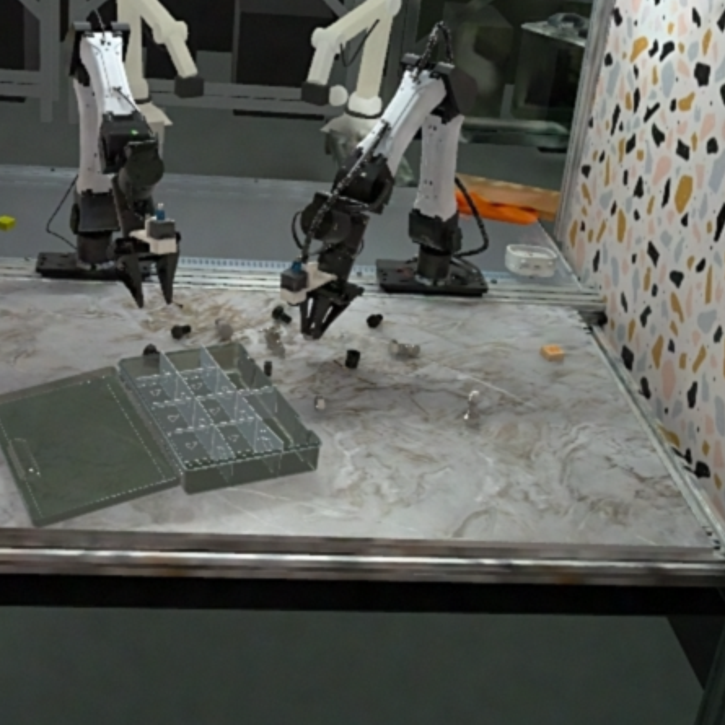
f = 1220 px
<question>In terms of depth, which comes first from the camera: the point at 608,147 or the grey compartment container at 176,417?</question>
<answer>the grey compartment container at 176,417</answer>
<question>Find out if the point at 652,310 is farther than 5 m from the camera
(yes/no)</question>
<answer>no</answer>
<question>At what distance from the camera does the point at 10,369 appear?</question>
<answer>1.82 m</answer>
<question>Give the depth of the point at 263,535 relative to the camera.</question>
<answer>1.54 m</answer>
<question>The point at 287,515: less than 2.9 m from camera? (yes/no)</question>
<answer>yes</answer>
